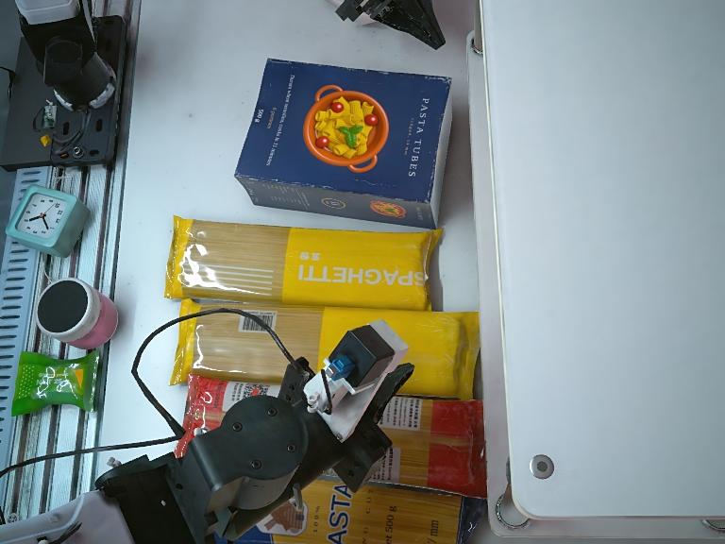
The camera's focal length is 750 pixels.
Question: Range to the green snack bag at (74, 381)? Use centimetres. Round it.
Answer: 75 centimeters.

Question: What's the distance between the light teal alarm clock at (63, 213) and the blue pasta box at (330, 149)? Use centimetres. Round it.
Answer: 30 centimeters.

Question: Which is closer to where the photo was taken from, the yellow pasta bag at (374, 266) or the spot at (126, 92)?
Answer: The yellow pasta bag at (374, 266).

